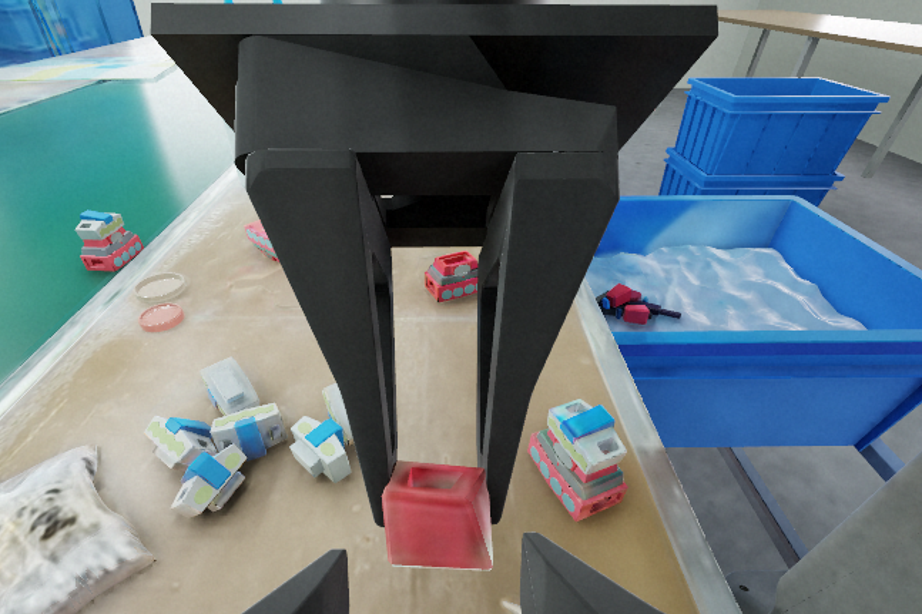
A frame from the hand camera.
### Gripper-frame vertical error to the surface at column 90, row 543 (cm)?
7.3 down

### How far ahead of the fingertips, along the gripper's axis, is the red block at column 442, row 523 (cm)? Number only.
1.0

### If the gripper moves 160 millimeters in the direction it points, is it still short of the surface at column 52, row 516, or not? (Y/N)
N

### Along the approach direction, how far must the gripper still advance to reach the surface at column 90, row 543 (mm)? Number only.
109

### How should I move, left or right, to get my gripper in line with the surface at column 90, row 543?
left

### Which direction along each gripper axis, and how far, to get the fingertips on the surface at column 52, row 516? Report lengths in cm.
18.2 to the left; 6.8 down; 12.2 forward

